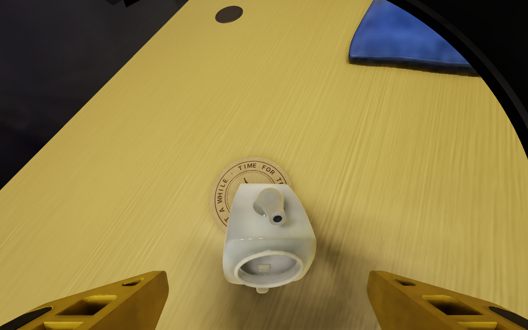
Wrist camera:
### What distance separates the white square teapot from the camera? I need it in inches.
From the viewpoint of this photo, the white square teapot is 4.6 inches away.

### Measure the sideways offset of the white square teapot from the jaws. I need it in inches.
The lateral move that lines the hand up with the white square teapot is 0.1 inches right.

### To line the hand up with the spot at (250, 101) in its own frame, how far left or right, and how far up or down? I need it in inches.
In gripper coordinates, pointing the fingers straight at the spot at (250, 101) calls for a shift of 0.8 inches left and 3.6 inches up.

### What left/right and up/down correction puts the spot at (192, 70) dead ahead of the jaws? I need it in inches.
The horizontal and vertical correction to target the spot at (192, 70) is 5.0 inches left and 5.7 inches up.

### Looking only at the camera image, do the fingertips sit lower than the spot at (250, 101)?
Yes.

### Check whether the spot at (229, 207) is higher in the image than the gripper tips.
Yes.

